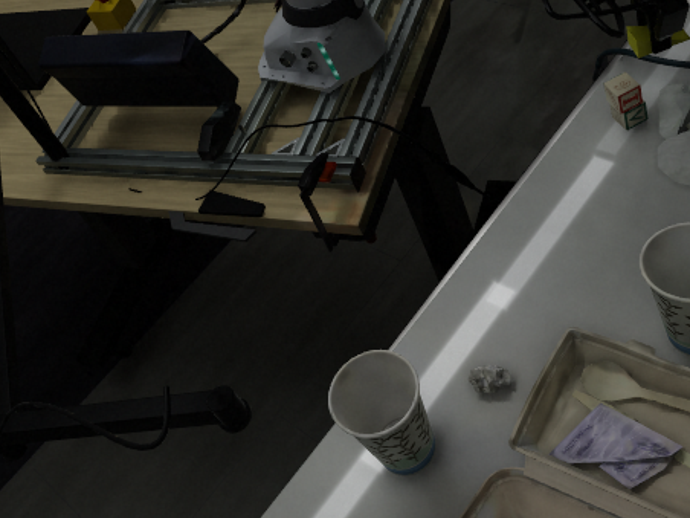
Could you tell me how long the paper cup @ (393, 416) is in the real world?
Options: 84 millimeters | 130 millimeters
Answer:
130 millimeters
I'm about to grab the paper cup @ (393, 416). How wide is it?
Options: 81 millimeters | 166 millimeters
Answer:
81 millimeters
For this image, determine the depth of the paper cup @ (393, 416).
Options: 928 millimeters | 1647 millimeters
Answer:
928 millimeters
